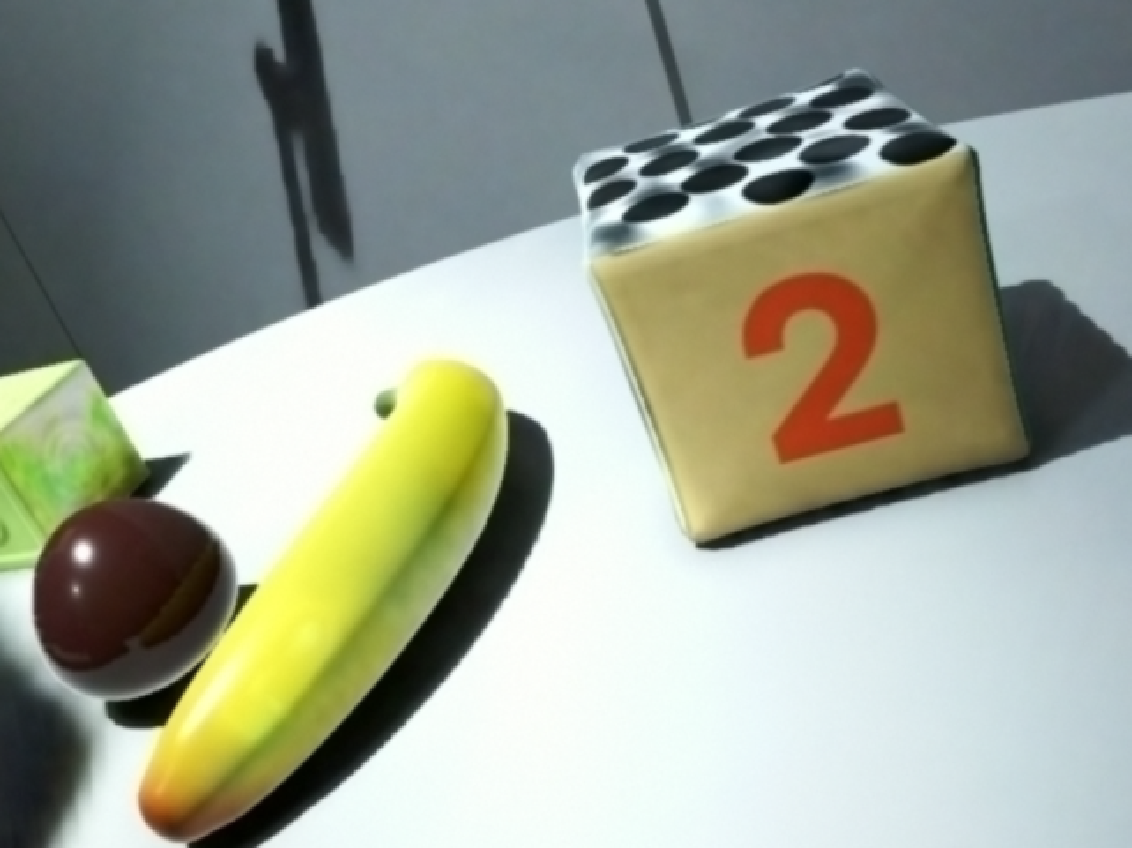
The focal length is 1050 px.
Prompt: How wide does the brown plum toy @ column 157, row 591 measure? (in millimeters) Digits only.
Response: 50

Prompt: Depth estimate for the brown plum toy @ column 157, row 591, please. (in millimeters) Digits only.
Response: 258

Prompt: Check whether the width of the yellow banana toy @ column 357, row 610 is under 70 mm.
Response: yes

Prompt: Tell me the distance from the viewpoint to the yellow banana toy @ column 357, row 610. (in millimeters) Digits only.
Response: 232

